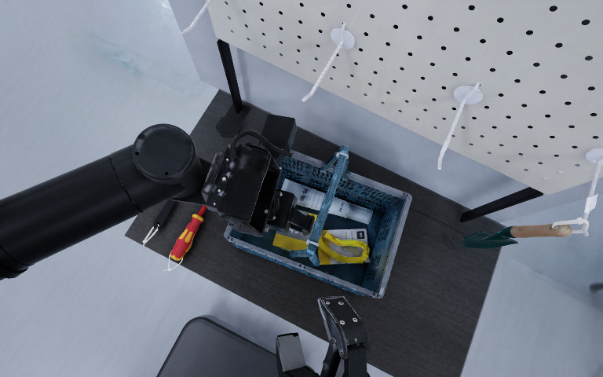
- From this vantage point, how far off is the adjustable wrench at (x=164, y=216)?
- It's about 74.0 centimetres away.
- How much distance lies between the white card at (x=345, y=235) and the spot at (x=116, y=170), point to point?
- roughly 47.8 centimetres
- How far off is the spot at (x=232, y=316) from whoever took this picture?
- Roughly 150.1 centimetres from the viewpoint.
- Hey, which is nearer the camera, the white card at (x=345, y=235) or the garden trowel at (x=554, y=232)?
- The garden trowel, it seems.
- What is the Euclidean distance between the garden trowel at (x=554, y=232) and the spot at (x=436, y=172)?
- That's roughly 30.5 centimetres.
